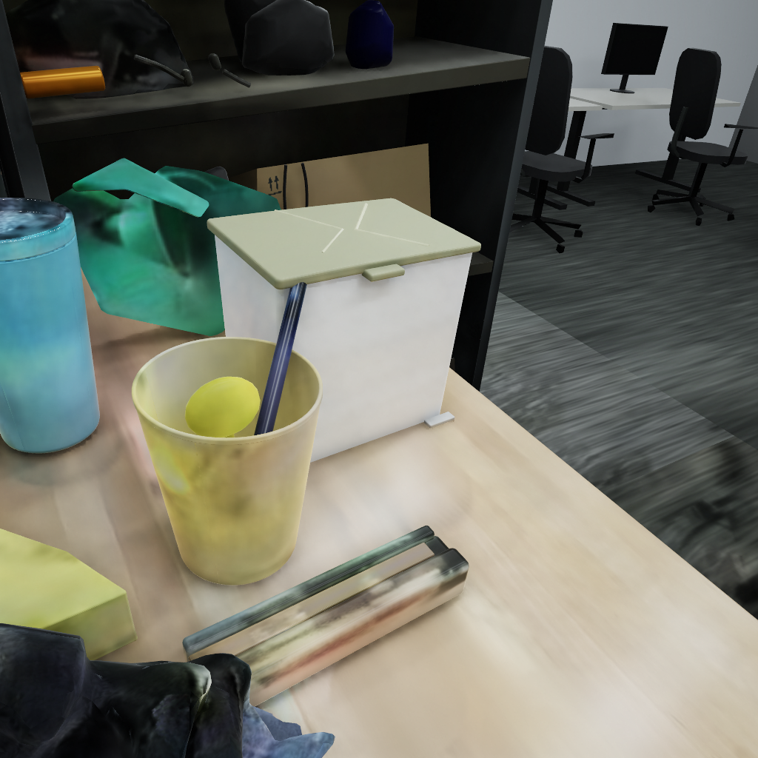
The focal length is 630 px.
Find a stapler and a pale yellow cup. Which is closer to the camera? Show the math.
Stapler: pixel (417, 562), depth ~ 35.8 cm
Pale yellow cup: pixel (231, 457), depth ~ 29.9 cm
Comparison: 29.9 < 35.8
Closer to the camera: pale yellow cup
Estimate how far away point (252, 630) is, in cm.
31.5
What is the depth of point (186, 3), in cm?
126.8
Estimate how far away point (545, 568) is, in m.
0.40
